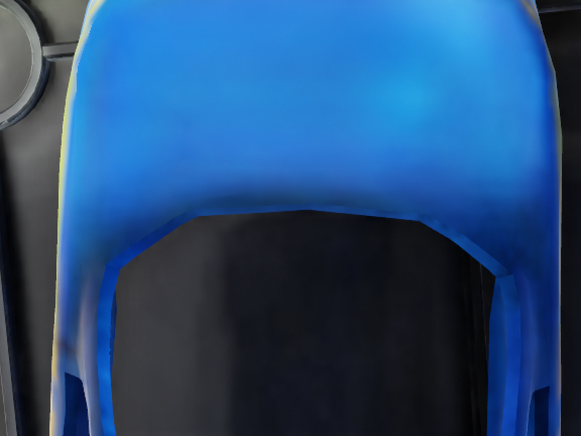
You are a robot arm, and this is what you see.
Operator: Compute the depth of the spot at column 122, row 131 in camera coordinates.
A: 8.3 cm B: 12.5 cm
Robot: A: 8.3 cm
Operator: Work out which of the spot at column 320, row 44 and the spot at column 192, row 281 is closer to the camera.
A: the spot at column 320, row 44 B: the spot at column 192, row 281
Robot: A: the spot at column 320, row 44
Operator: Give the depth of the spot at column 270, row 330 relative to the camera.
A: 11.9 cm B: 16.8 cm
Robot: A: 11.9 cm
Operator: Need depth of the spot at column 153, row 398 from the camera.
A: 19.9 cm B: 11.9 cm
Robot: B: 11.9 cm
Operator: Please tell me the depth of the spot at column 492, row 74 as seen from the camera.
A: 26.8 cm B: 4.7 cm C: 8.4 cm D: 15.0 cm
Robot: C: 8.4 cm
Operator: Distance of the spot at column 492, row 74 relative to the spot at column 320, row 44?
Robot: 1.7 cm
